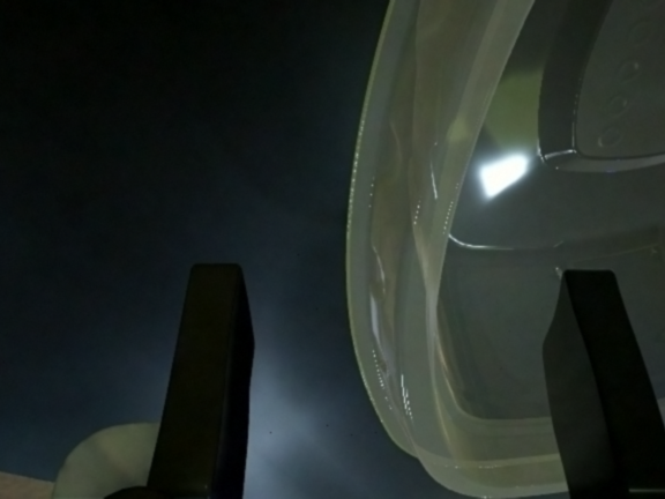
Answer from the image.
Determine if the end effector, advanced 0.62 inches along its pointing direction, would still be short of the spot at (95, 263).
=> yes
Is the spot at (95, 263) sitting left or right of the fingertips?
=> left
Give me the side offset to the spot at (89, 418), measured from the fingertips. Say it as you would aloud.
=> left three inches
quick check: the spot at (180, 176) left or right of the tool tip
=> left
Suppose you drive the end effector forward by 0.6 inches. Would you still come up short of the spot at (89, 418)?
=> yes
